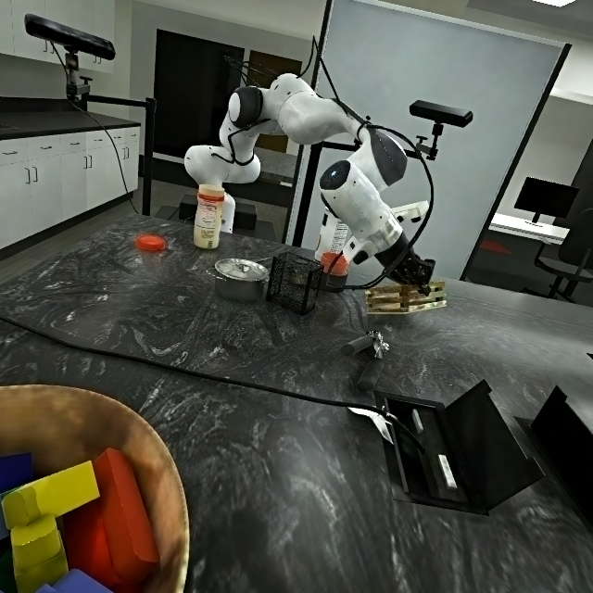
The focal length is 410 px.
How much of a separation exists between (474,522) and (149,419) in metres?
0.434

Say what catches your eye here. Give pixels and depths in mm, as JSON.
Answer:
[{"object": "light wooden box", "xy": [402, 307], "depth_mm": 886}, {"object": "silver round container", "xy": [242, 294], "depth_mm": 913}, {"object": "black open frame box", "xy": [283, 255], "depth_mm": 947}]

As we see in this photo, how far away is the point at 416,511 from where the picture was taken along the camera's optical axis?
50.3 centimetres

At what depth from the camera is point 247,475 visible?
0.502 metres

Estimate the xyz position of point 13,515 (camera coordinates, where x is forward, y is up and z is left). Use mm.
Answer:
(313, -167, 215)

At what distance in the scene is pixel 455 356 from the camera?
0.889m

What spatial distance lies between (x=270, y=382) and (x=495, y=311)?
798 mm

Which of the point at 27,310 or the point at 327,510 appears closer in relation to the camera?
the point at 327,510

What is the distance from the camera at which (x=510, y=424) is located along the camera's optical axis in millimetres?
703

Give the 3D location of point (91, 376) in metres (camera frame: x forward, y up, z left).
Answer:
(0.605, -0.118, 0.301)

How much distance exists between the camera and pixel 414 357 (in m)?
0.850

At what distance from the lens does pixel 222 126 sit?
1218mm

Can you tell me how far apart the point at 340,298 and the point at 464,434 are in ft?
1.590

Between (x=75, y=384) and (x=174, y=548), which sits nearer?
(x=174, y=548)

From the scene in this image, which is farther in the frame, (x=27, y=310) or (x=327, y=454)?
(x=27, y=310)

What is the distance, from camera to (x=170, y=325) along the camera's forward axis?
0.773 meters

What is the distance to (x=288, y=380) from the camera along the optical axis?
69.2 centimetres

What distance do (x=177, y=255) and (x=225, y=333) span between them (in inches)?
15.64
